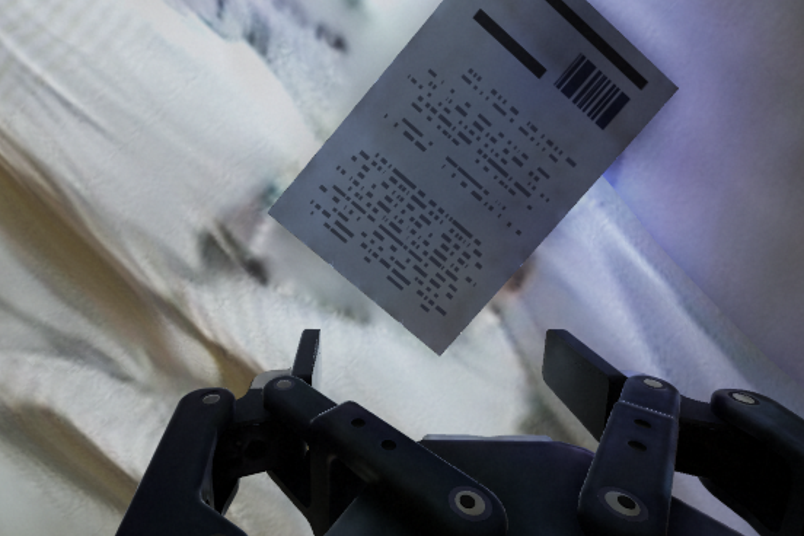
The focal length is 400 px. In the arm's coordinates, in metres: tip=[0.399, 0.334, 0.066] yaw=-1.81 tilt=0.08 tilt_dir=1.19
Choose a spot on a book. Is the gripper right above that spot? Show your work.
Book: at (482, 66)
Where the gripper would land: (414, 294)
Error right in the image ≈ 0.033 m
Error up in the image ≈ 0.124 m
Image right, in the arm's axes = (cos(yaw), sin(yaw)) = (cos(-1.81), sin(-1.81)) = (-0.237, -0.972)
Image up, in the arm's axes = (-sin(yaw), cos(yaw)) = (0.972, -0.237)
Move = error right * image right + error up * image up = 0.033 * (-0.237, -0.972) + 0.124 * (0.972, -0.237) = (0.113, -0.061) m
New position = tip + move = (0.399, 0.334) + (0.113, -0.061) = (0.512, 0.273) m
Length of the move = sqrt(0.113^2 + (-0.061)^2) = 0.128 m
Lined up (within 0.02 m)? 0.128 >= 0.02, so no
